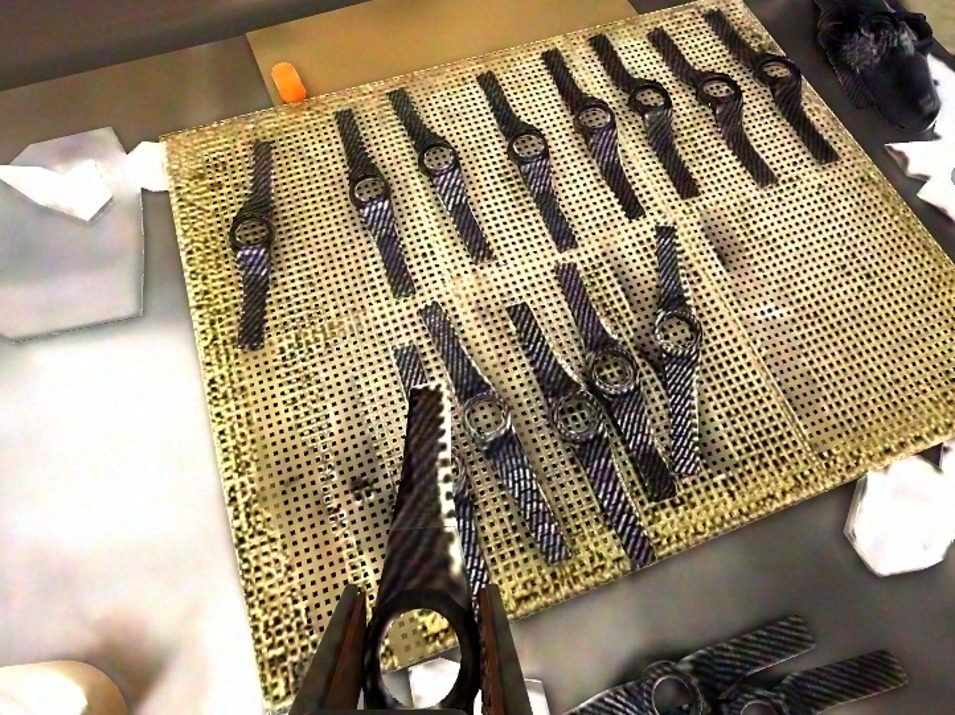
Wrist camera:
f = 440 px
What distance lies between the black watch strap at (470, 230) and the tips of the gripper? Say it as you would aloud.

thirty-one centimetres

How much more must the gripper move forward for its fingers to be level with the white crumpled tissue at (922, 504)? Say it as you would aloud.

seventeen centimetres

Lateral shift needed to align the end effector with the white crumpled tissue at (922, 504)? Say it as you would aloud.

thirty-five centimetres right

